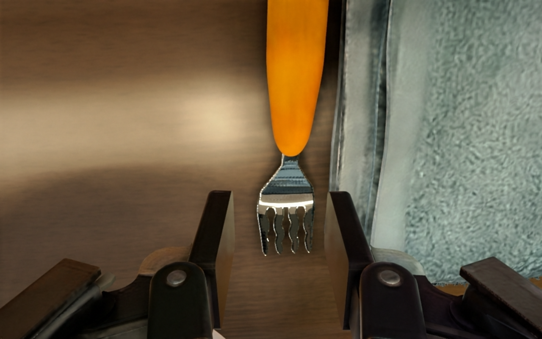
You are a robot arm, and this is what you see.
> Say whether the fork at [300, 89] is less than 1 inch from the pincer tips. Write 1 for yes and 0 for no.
0
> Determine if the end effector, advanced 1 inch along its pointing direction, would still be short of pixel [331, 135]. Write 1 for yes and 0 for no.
1
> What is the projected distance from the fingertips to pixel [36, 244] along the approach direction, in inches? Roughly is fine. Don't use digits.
two inches
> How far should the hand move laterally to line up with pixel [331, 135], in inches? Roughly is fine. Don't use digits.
right: one inch
